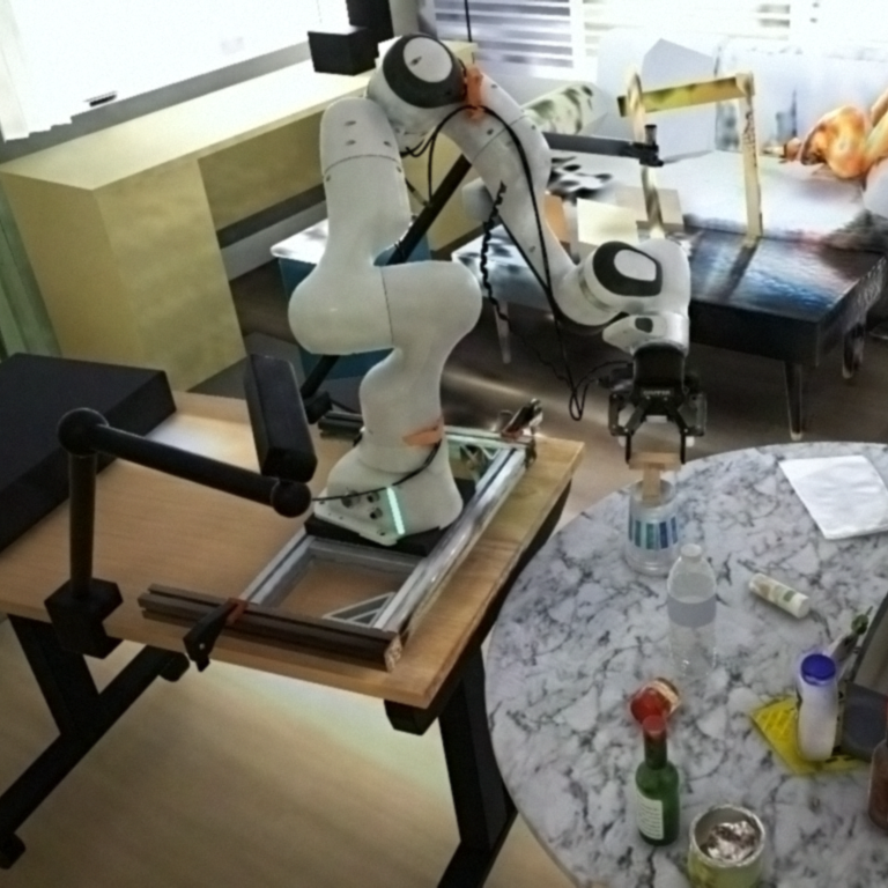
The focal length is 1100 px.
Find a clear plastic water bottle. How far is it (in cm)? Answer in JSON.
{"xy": [687, 589], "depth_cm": 137.9}
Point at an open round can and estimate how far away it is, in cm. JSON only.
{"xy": [741, 843], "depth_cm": 118.0}
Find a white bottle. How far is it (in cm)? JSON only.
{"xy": [820, 716], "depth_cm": 127.2}
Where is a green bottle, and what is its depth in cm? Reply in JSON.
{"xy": [657, 782], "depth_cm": 118.8}
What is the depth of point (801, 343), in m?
3.05
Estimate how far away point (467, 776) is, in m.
1.91
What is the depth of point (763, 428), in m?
3.38
